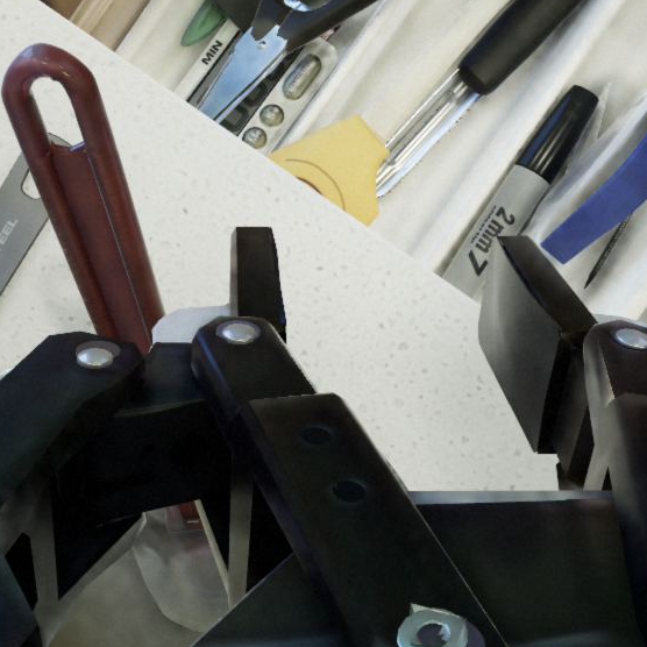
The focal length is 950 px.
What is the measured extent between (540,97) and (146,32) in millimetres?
199

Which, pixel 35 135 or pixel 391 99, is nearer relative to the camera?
pixel 35 135

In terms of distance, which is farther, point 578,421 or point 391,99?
point 391,99

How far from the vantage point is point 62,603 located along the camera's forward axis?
0.111 metres

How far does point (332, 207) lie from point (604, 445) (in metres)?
0.256

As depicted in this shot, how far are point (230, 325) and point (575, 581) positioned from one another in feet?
0.176

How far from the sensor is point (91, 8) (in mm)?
418

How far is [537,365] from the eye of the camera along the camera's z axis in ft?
0.477

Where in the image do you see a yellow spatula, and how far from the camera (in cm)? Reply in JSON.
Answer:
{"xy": [347, 171], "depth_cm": 46.0}

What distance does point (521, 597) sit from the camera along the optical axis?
0.291 ft

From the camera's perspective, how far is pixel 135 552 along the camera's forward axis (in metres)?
0.316

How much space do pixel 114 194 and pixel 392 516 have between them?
139 millimetres

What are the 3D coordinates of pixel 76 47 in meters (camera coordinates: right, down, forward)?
(-0.094, -0.105, 0.352)

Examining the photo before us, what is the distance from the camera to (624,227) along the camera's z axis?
510 mm

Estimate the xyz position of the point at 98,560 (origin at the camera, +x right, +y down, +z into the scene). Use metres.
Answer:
(-0.028, 0.029, 0.116)

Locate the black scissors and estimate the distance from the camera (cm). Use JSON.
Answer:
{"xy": [253, 63], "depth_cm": 46.0}

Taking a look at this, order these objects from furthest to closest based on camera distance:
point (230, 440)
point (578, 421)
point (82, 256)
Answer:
point (82, 256), point (578, 421), point (230, 440)

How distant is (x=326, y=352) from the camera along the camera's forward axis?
0.362 meters

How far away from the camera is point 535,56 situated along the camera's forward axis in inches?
20.21

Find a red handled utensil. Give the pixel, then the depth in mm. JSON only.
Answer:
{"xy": [111, 230], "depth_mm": 217}
